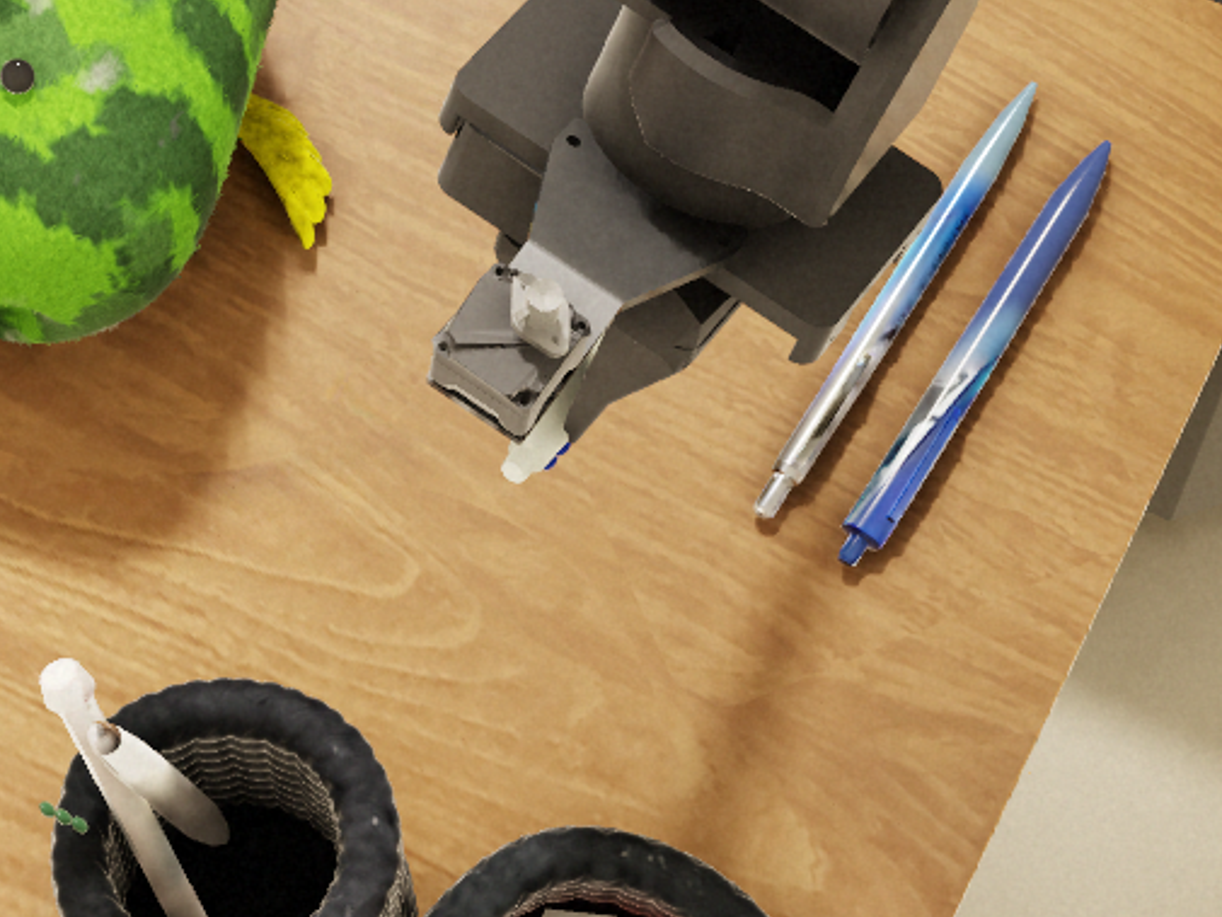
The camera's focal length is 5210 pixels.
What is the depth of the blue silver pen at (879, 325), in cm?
147.0
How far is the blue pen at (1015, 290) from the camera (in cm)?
146.5
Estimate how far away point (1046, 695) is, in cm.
137.1
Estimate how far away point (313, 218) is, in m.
1.402
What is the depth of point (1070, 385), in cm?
139.8
